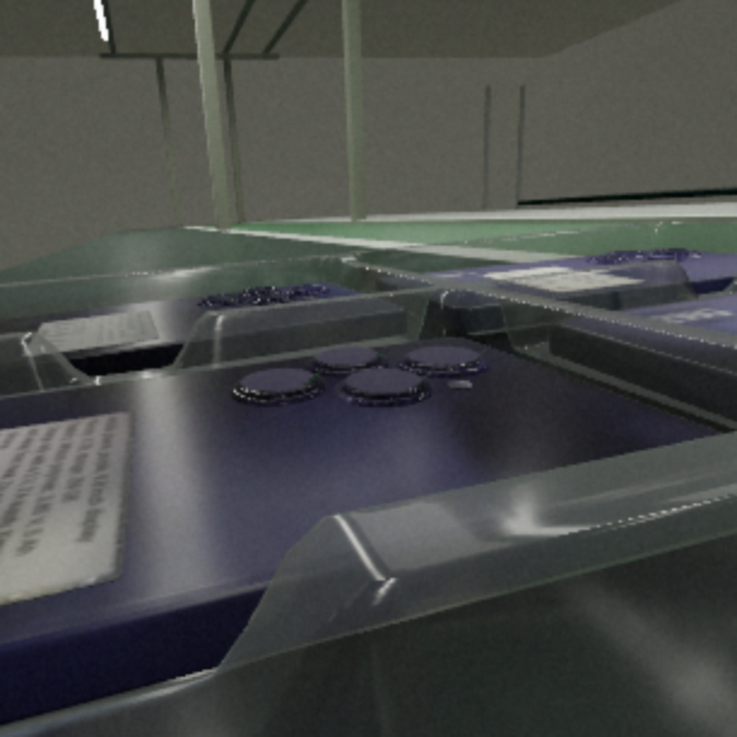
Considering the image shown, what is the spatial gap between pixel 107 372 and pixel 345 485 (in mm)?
103

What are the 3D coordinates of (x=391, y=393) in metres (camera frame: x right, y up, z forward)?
(0.003, -0.005, 0.097)

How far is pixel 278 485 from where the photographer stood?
68mm

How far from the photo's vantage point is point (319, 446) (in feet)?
0.260

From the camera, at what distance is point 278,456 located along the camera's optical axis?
0.076m

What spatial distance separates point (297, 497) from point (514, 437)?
0.035 m

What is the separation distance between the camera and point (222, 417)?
91mm

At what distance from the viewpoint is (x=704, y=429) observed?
0.275 feet

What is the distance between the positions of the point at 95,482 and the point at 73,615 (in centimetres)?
2.6

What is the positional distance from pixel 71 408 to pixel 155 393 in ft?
0.054

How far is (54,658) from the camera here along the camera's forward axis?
0.044m

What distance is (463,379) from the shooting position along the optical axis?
0.356 feet

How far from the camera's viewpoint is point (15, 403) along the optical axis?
0.100 m

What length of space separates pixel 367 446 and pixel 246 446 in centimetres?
1.8

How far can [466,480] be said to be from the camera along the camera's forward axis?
7.0 cm

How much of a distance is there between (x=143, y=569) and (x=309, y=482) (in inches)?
0.93

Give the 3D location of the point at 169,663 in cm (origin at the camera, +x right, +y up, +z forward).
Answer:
(-1.9, -2.8, 4.8)

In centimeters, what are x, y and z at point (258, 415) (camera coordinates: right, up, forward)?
(-2.0, -0.8, 9.1)
